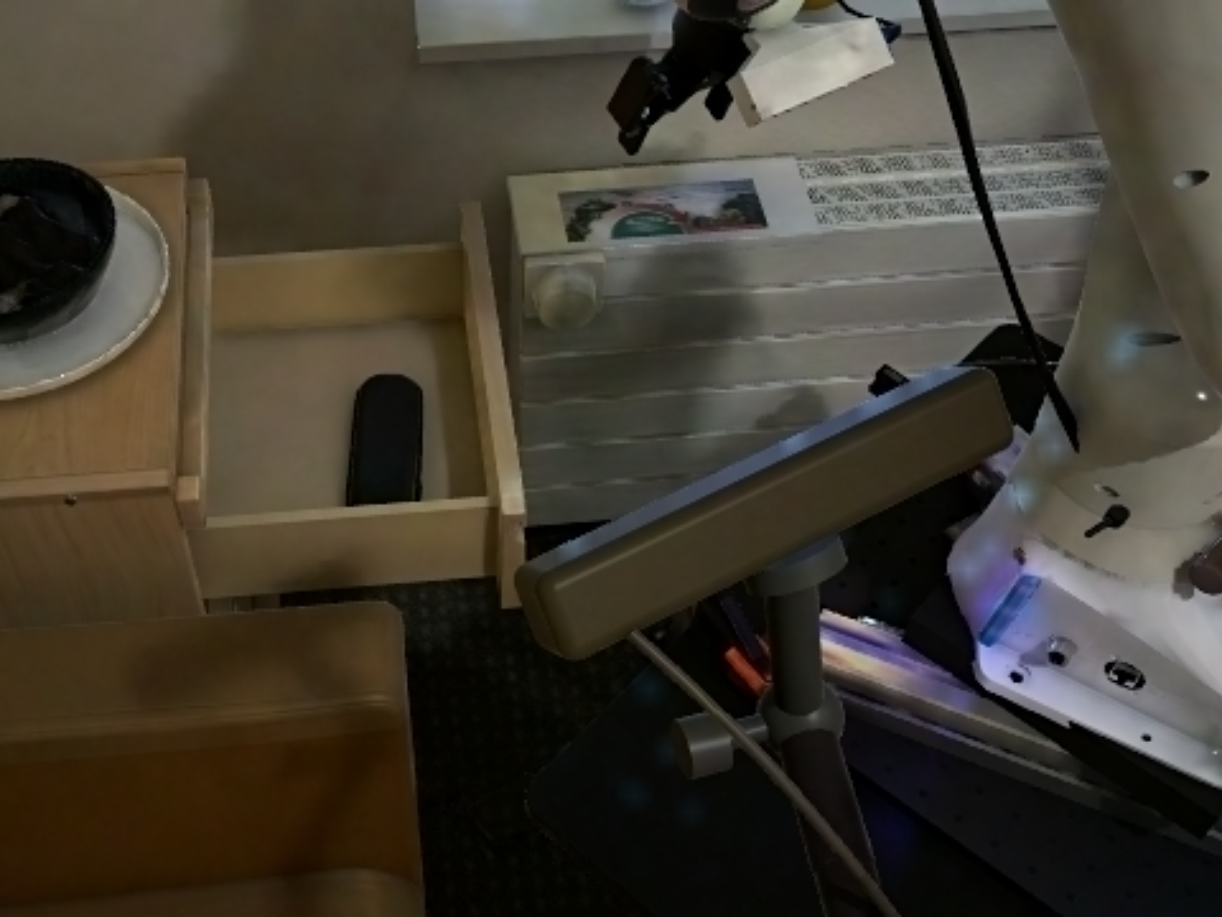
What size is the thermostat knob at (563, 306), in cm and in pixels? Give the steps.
True size ≈ 6.6 cm
Endpoints: (563, 264), (563, 330)
Size in the image = 330 - 264 = 66 px
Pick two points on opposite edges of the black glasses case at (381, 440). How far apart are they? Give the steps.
True size ≈ 6.4 cm
Endpoints: (351, 440), (422, 440)
Size in the image = 422 - 351 = 71 px
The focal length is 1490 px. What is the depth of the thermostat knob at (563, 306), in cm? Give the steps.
Depth = focal length * true size / size in the image = 1490 * 6.6 / 66 = 149.0 cm
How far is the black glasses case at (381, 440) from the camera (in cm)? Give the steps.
Depth = focal length * true size / size in the image = 1490 * 6.4 / 71 = 134.3 cm
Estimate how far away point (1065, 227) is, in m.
1.515
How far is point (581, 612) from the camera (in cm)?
45.4
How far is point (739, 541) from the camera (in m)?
0.468
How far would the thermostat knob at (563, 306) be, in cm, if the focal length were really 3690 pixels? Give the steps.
Depth = focal length * true size / size in the image = 3690 * 6.6 / 66 = 369.0 cm
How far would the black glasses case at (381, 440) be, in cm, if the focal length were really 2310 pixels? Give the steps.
Depth = focal length * true size / size in the image = 2310 * 6.4 / 71 = 208.2 cm
